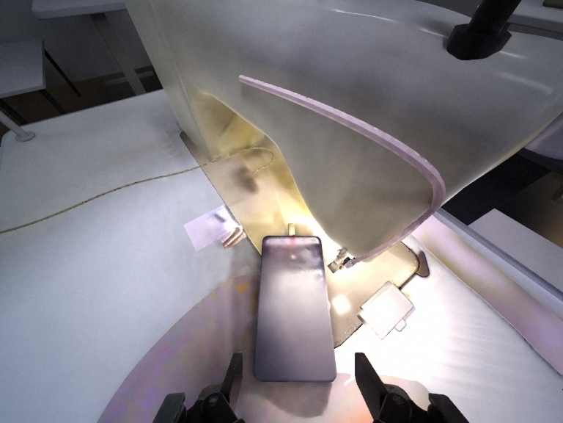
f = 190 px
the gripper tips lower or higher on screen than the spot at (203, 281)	lower
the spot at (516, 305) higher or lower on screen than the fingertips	higher
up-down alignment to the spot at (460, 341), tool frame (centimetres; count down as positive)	1.9
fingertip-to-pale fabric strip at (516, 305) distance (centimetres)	26.5
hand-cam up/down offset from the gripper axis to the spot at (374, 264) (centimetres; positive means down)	-5.3
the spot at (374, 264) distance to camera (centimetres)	25.4
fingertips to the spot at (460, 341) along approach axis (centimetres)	4.5
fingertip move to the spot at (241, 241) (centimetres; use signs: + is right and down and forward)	[-6.9, -8.1, 10.7]
